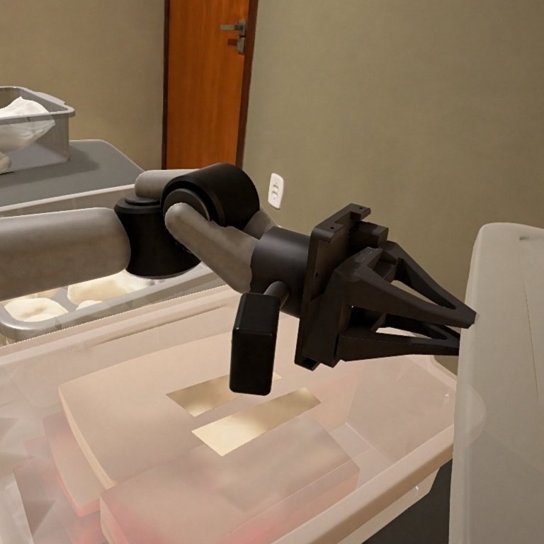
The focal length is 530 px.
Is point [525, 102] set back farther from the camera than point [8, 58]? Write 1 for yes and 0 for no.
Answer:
0
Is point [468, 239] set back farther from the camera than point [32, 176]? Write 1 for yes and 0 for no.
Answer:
1
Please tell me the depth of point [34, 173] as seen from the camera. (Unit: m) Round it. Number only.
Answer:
1.1
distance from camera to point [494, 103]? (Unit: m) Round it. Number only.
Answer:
1.3
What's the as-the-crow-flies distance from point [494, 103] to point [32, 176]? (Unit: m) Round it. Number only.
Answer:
1.1
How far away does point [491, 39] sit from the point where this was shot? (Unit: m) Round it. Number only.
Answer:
1.2
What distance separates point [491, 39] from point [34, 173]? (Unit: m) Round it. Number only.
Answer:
1.1
